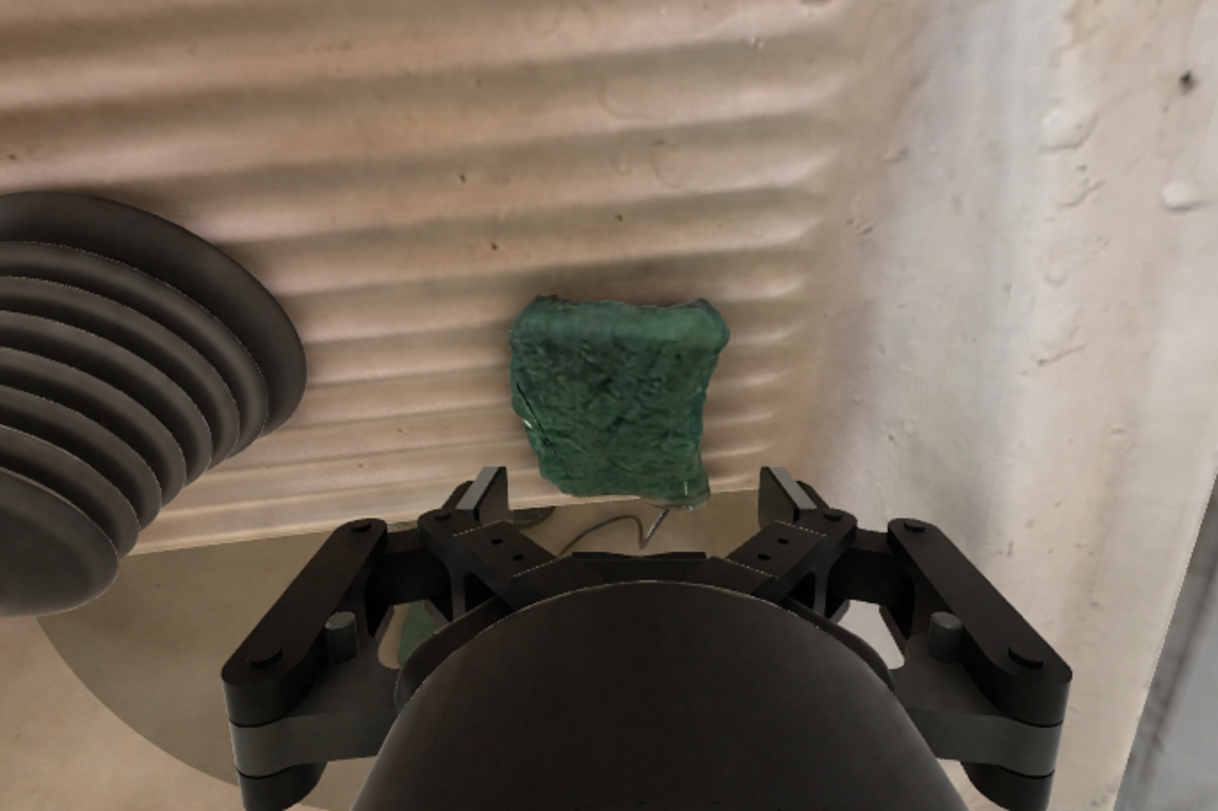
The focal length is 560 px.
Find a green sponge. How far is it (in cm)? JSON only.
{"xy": [586, 405], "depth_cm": 21.5}
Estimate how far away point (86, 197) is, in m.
0.166
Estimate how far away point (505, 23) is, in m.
0.151
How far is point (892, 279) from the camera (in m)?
0.198
